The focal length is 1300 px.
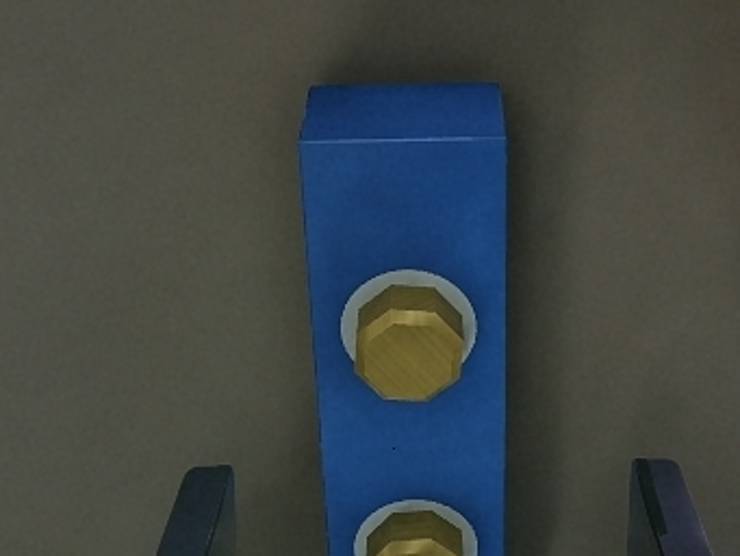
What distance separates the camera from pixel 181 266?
22.5 centimetres

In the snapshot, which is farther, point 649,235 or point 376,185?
point 649,235

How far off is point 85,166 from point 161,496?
0.226 ft

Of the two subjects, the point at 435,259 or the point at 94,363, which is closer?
the point at 435,259

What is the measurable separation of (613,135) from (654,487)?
0.066 metres

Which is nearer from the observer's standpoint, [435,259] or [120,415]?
[435,259]

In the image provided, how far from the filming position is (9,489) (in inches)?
9.87

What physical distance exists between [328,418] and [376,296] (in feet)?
0.080

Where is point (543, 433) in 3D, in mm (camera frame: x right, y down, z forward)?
(32, 28, 240)

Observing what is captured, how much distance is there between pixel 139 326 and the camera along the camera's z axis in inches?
9.11

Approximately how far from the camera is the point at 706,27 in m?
0.200

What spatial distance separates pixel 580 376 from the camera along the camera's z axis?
0.233m

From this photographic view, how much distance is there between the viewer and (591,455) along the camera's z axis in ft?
0.793

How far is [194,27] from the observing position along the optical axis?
0.203 metres

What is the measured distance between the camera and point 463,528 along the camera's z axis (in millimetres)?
221

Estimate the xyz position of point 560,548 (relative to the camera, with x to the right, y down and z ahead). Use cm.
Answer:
(3.7, 5.2, 25.3)

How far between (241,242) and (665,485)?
0.286ft

